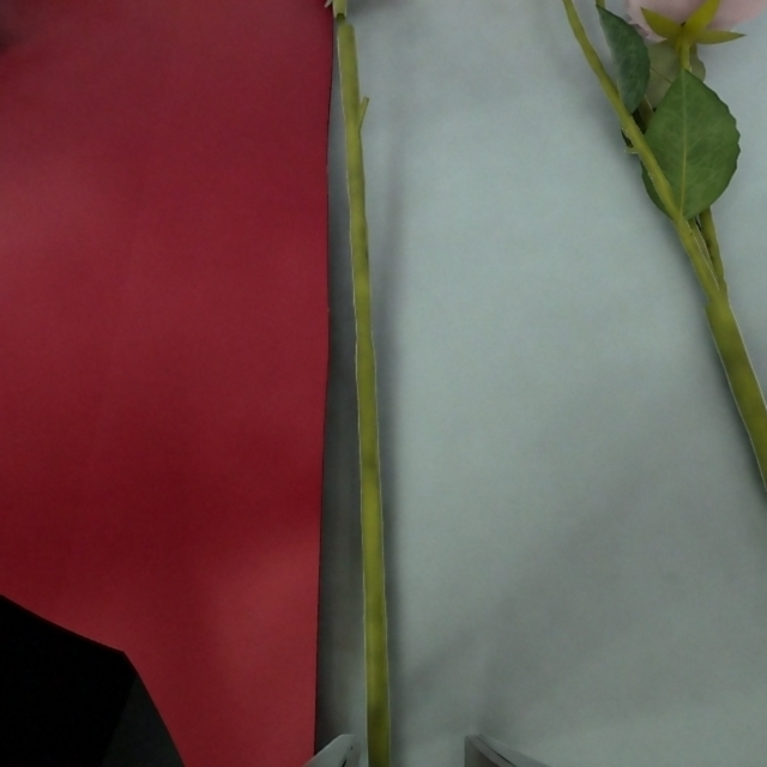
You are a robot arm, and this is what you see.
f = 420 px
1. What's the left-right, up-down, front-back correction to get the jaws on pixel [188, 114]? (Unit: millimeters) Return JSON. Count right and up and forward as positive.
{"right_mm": -81, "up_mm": 163, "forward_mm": 98}
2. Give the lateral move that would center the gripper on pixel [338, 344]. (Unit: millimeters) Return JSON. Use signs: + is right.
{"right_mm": -21}
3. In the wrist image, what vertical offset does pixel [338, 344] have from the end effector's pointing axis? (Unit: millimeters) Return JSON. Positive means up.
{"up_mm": 78}
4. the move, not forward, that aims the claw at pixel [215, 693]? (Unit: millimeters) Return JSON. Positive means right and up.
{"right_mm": -46, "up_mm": 0}
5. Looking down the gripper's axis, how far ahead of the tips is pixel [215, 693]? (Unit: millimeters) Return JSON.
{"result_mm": 7}
